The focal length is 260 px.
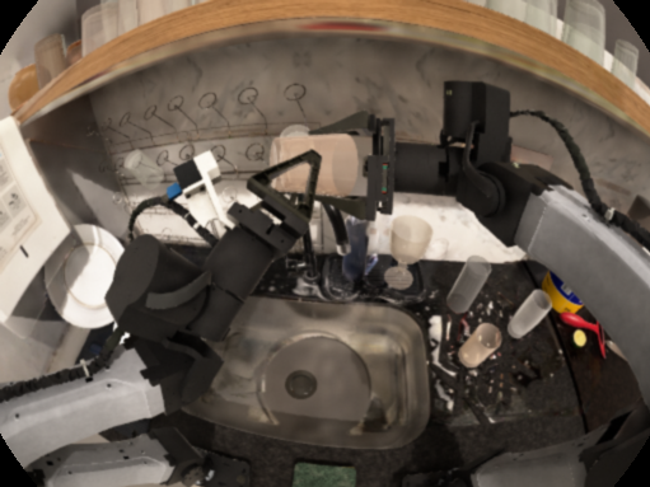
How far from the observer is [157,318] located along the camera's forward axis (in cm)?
16.4

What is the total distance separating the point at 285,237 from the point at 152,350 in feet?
0.54

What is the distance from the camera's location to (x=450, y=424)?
1.236 feet

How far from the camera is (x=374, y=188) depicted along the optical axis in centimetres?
25.4

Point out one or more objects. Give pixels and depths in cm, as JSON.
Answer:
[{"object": "black tray", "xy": [378, 263], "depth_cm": 70.1}, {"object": "empty translucent glass", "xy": [528, 312], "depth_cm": 44.2}]

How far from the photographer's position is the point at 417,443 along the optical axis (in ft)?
1.17

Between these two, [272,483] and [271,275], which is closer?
[272,483]

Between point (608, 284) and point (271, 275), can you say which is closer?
point (608, 284)

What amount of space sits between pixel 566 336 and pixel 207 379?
823 millimetres

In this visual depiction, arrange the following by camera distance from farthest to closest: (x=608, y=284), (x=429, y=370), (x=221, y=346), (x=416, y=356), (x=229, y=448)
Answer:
(x=221, y=346), (x=416, y=356), (x=429, y=370), (x=229, y=448), (x=608, y=284)

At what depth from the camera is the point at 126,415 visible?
14.0 centimetres

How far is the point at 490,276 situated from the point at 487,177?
61.9 centimetres

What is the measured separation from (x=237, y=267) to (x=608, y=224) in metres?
0.30

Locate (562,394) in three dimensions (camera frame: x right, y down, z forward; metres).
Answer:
(0.572, 0.364, 0.357)

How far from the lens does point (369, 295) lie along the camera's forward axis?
1.983 ft

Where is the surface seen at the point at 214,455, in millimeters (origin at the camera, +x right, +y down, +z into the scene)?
(-198, 379, 324)

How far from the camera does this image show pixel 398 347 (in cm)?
65.8

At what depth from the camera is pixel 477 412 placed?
0.38 meters
